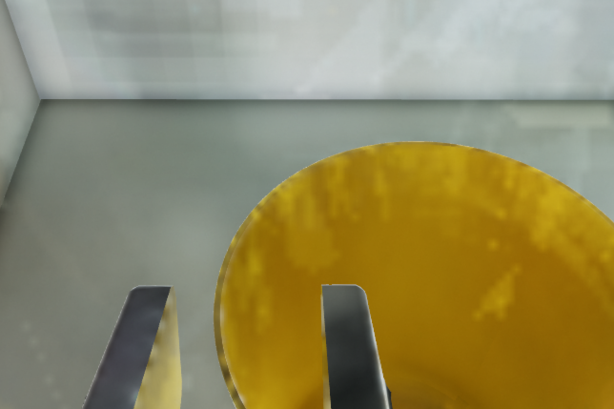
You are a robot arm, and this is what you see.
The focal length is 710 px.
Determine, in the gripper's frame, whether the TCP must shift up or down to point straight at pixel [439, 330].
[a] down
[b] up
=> [a] down
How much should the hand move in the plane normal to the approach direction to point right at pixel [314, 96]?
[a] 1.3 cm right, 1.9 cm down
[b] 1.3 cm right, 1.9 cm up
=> [a] 1.3 cm right, 1.9 cm down
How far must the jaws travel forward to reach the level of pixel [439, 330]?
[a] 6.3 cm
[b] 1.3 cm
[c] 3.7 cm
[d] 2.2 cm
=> [a] 6.3 cm
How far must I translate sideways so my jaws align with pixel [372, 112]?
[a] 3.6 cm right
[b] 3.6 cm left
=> [a] 3.6 cm right
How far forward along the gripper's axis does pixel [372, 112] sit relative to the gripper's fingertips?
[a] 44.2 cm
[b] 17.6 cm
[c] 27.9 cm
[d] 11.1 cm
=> [b] 17.6 cm
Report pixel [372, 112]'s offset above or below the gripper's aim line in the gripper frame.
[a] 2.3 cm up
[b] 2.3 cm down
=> [b] 2.3 cm down
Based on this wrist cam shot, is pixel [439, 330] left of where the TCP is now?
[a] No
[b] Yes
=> [a] No
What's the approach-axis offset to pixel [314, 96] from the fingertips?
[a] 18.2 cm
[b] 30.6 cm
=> [a] 18.2 cm
